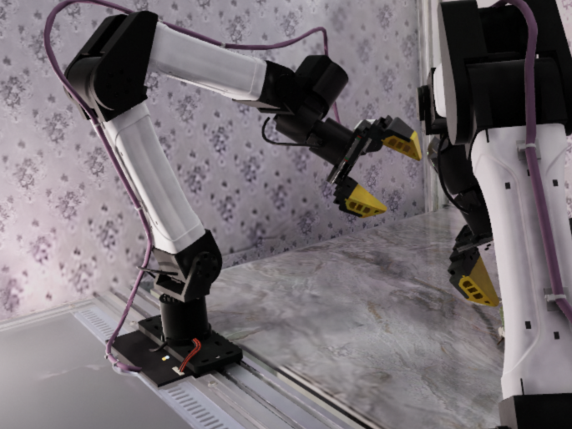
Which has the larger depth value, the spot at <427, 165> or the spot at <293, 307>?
the spot at <427, 165>
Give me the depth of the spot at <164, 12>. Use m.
1.23 m
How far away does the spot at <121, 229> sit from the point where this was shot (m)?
1.25 m
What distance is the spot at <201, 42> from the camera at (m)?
0.92 m
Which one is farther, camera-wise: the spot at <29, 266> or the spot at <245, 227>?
the spot at <245, 227>
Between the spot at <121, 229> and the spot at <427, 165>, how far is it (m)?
0.70 m
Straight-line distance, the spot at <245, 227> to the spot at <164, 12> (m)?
0.42 m
